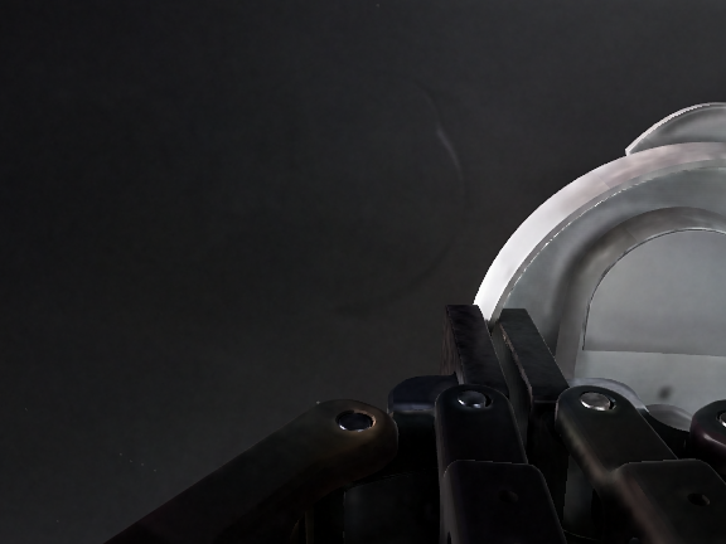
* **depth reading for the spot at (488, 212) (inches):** 12.8
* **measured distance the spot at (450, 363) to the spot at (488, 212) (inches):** 6.9
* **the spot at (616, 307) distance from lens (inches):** 6.7
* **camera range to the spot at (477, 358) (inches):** 5.7
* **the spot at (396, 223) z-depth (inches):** 12.8
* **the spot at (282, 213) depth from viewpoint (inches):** 12.7
